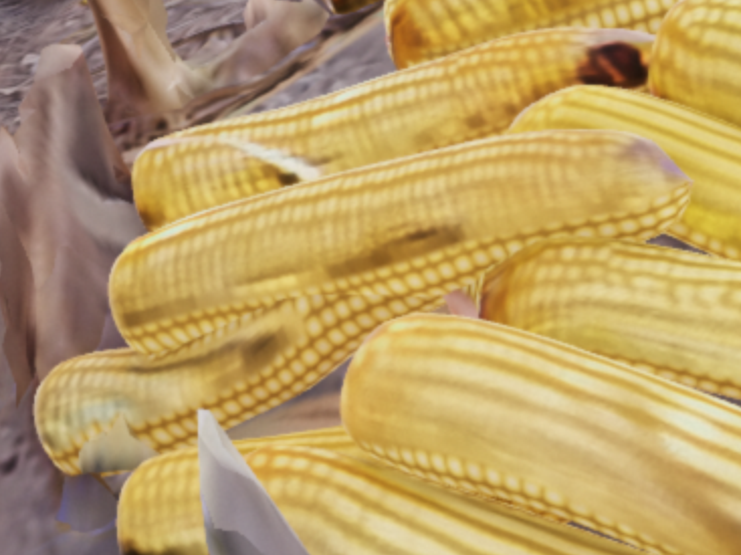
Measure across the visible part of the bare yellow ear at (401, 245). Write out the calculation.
Actual size ≈ 4.9 cm
Endpoints: (381, 161), (413, 296)
Size in the image = √((413 − 381)² + (296 − 161)²) = 139 px
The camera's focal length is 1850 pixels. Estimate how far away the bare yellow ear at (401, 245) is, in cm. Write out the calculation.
Depth = focal length × actual size / size in the image = 1850 × 4.9 / 139 = 65.2 cm
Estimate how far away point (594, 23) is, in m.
0.736
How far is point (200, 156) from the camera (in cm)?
74.5
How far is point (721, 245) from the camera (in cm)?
62.3
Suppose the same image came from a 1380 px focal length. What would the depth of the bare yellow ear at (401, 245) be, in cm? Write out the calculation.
Depth = focal length × actual size / size in the image = 1380 × 4.9 / 139 = 48.6 cm
